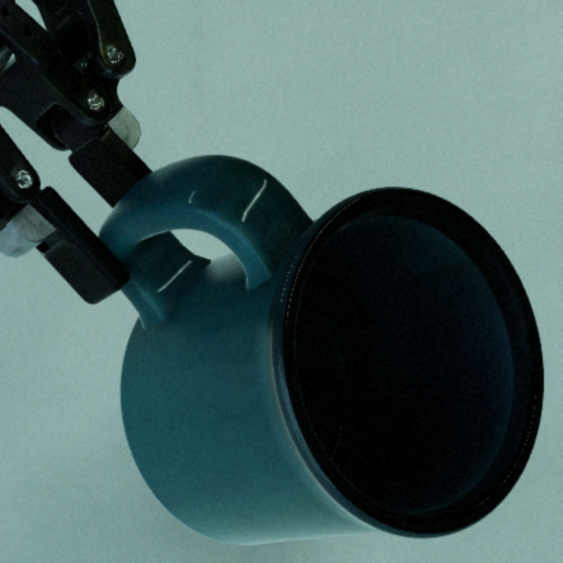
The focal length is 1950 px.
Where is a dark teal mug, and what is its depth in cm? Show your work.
Location: (436, 404)
Edge pixels: (124, 353), (540, 338)
Size in pixels = √((540 - 124)² + (353 - 338)²) = 416 px
Real size ≈ 12.9 cm
Distance from the camera = focal length × real size / size in pixels = 1950 × 12.9 / 416 = 60.5 cm
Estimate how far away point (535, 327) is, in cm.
60.4
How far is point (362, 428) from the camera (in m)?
0.656
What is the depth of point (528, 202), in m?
0.781
